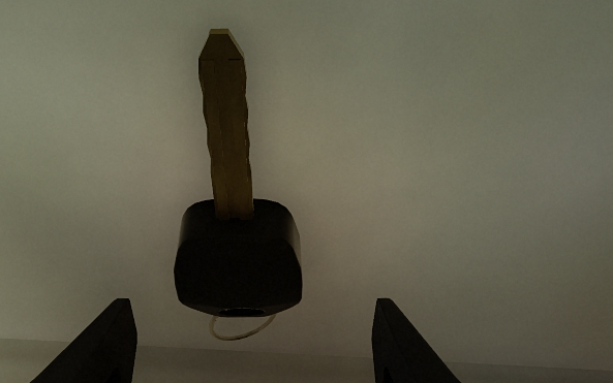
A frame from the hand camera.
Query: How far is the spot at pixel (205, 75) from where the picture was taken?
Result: approximately 3.6in
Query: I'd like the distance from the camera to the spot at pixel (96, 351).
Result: approximately 4.0in
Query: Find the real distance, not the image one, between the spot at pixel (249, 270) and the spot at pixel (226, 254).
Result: approximately 0.3in
